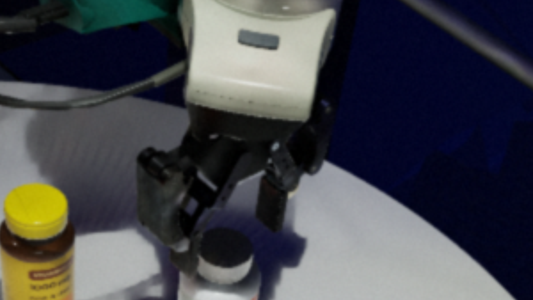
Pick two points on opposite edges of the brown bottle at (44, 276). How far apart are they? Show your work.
True size ≈ 4.7 cm
Edge pixels: (2, 276), (74, 276)
Size in pixels = 74 - 2 = 72 px
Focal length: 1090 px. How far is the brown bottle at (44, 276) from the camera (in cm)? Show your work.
Distance = focal length × true size / size in pixels = 1090 × 4.7 / 72 = 71.2 cm
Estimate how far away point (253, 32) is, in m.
0.554
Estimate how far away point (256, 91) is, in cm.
54.3
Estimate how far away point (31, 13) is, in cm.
59.5
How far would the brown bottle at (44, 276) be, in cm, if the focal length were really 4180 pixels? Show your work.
Distance = focal length × true size / size in pixels = 4180 × 4.7 / 72 = 272.9 cm
